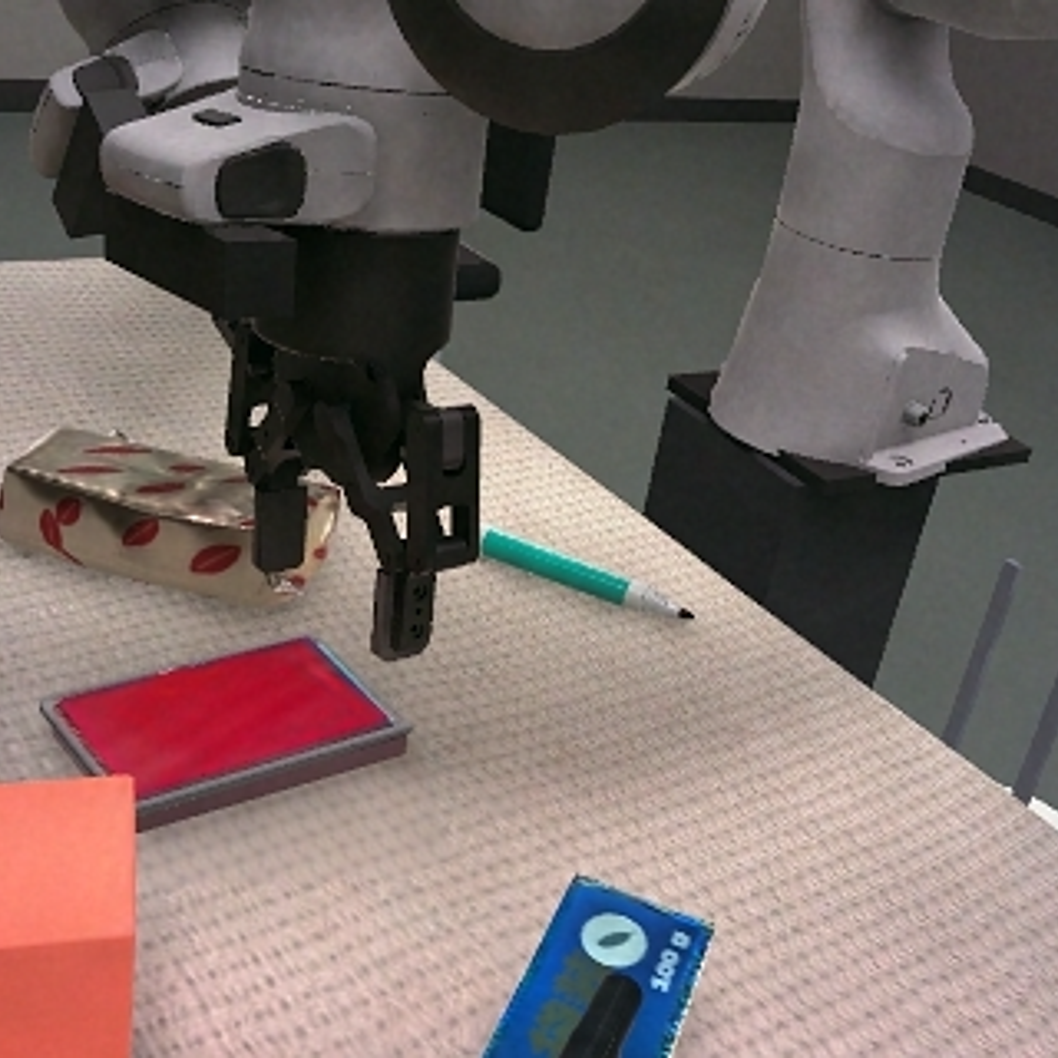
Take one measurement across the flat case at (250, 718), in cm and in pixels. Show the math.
Actual size ≈ 12.8 cm
Endpoints: (79, 768), (372, 684)
Size in pixels = sqrt((372 - 79)^2 + (768 - 684)^2) = 305 px
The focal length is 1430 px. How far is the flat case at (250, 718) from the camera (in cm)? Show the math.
Depth = focal length * actual size / size in pixels = 1430 * 12.8 / 305 = 60.0 cm
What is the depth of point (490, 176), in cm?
189.1
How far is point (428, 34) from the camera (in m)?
0.387
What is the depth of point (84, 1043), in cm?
41.9
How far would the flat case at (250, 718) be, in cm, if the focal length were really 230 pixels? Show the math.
Depth = focal length * actual size / size in pixels = 230 * 12.8 / 305 = 9.7 cm
